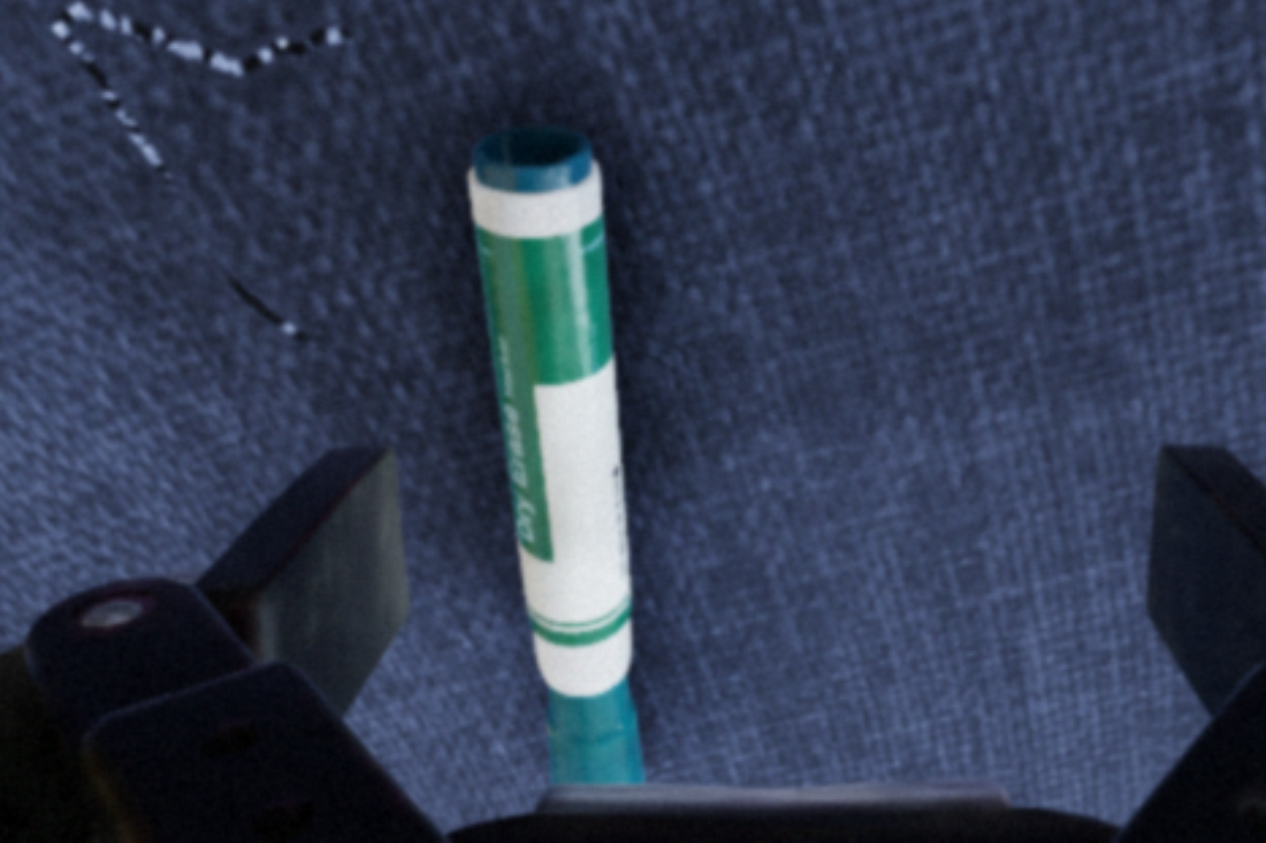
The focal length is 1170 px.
[request] I want to know how far the marker at pixel 557,210 is from the camera. Round it. Reply in plain English.
[reply] That's 15 cm.
